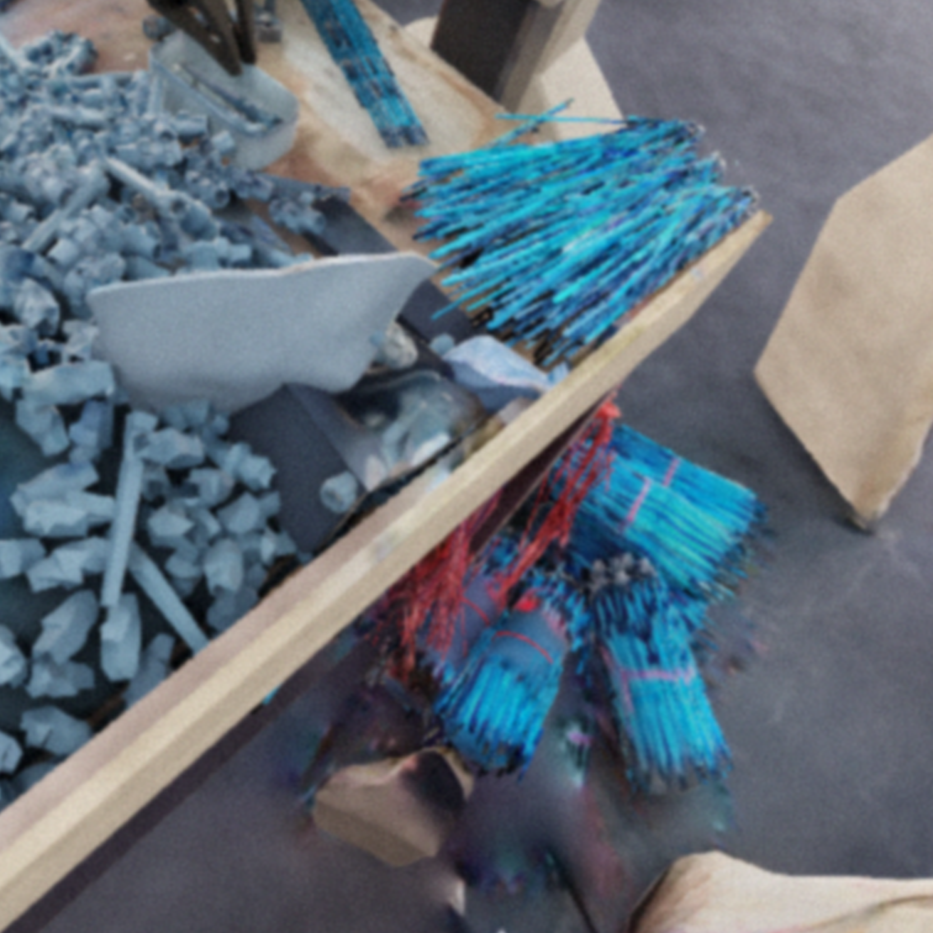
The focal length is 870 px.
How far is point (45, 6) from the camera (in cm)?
72.2
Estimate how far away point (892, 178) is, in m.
1.446
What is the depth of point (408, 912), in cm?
115.3
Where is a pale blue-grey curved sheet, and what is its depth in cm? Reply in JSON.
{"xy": [265, 341], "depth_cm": 43.9}
